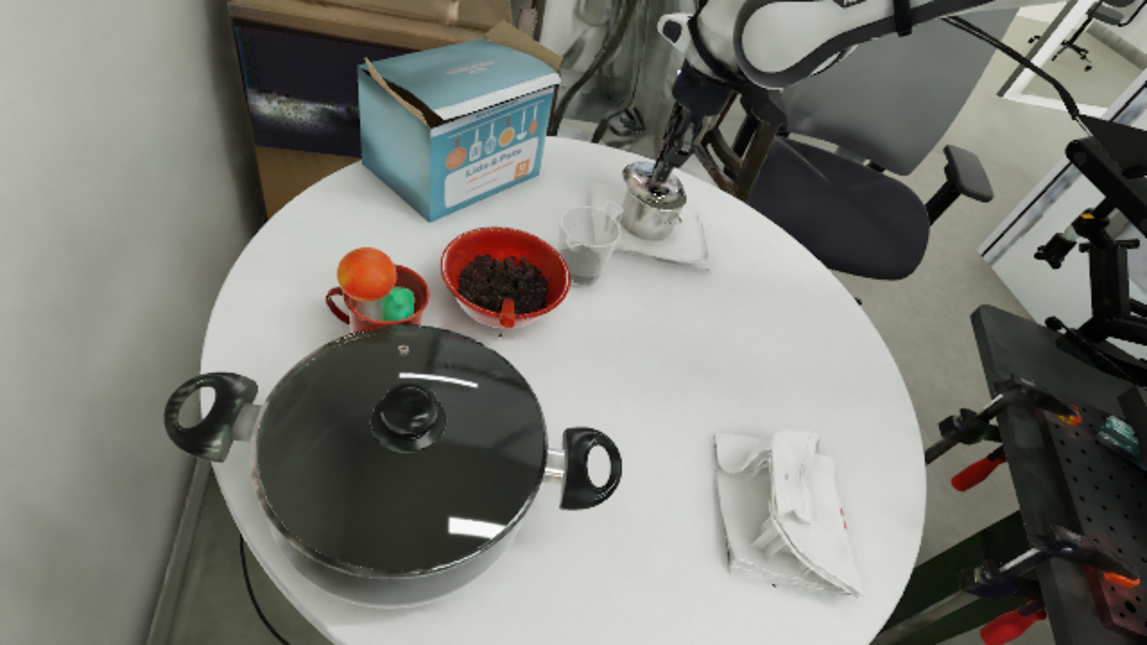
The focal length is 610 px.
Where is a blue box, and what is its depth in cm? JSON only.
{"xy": [434, 160], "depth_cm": 80.1}
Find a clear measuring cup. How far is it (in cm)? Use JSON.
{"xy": [590, 224], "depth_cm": 86.3}
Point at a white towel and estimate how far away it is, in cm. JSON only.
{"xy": [775, 490], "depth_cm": 61.2}
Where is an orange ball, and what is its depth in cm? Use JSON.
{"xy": [357, 275], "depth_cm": 62.9}
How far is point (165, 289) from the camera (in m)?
1.098
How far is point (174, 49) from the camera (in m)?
1.098
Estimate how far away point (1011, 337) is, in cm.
86.0
